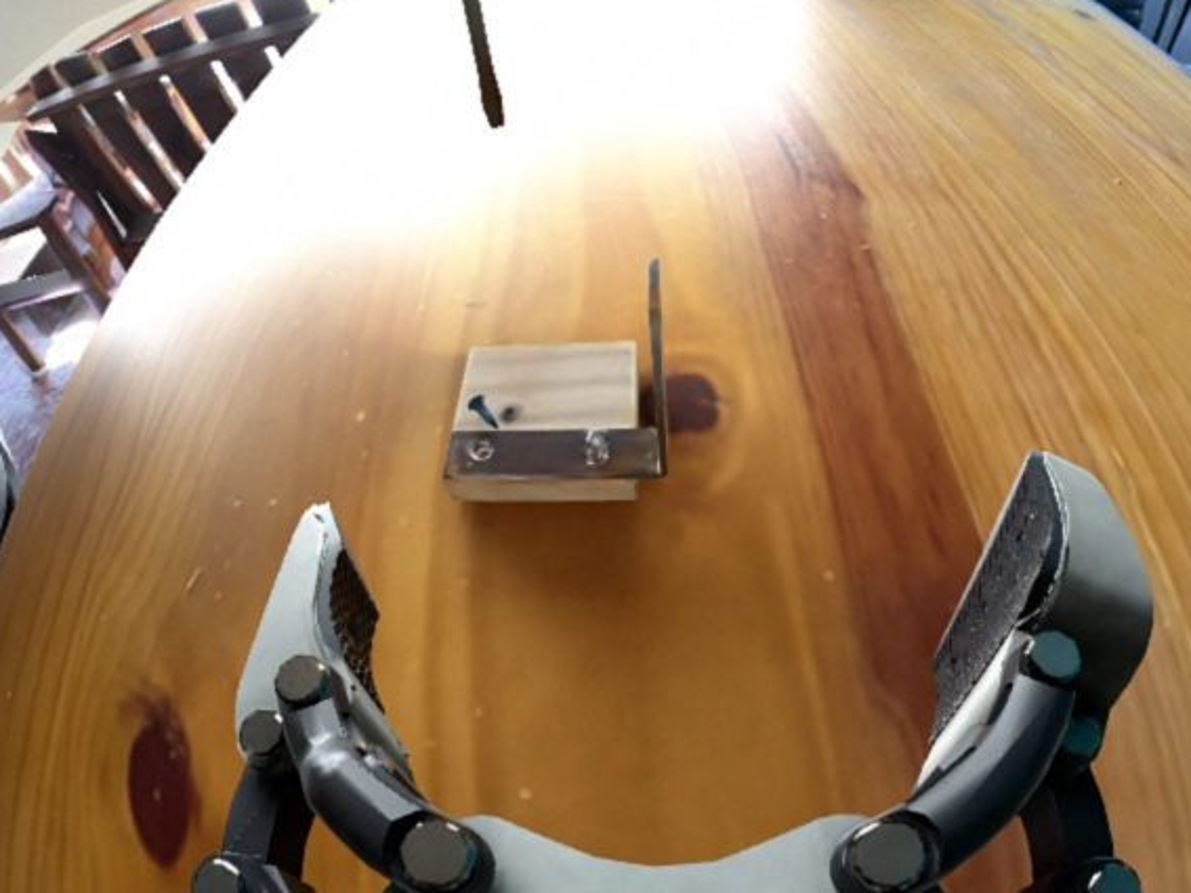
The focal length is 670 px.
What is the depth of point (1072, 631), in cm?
7.2
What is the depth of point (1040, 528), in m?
0.08
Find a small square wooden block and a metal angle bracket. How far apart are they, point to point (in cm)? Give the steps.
Small square wooden block: at (528, 398), depth ≈ 19.2 cm
Metal angle bracket: at (540, 448), depth ≈ 17.8 cm
Gap across the image ≈ 1.4 cm
Depth gap = 19.2 − 17.8 = 1.4 cm
Straight-line distance = √(gap across the image² + depth gap²) = √(1.4² + 1.4²) = 2.0 cm
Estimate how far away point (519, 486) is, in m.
0.17
